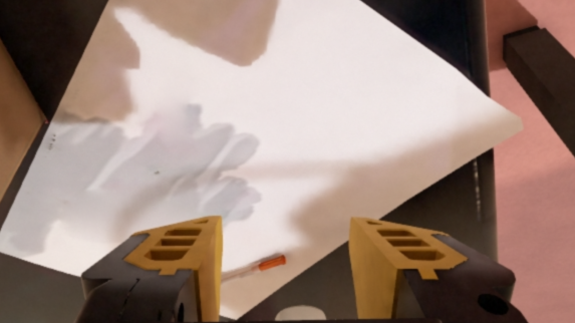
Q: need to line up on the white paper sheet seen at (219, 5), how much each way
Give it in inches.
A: left: 1.1 inches, up: 3.2 inches
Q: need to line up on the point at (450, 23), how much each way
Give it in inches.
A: right: 3.0 inches, up: 2.8 inches
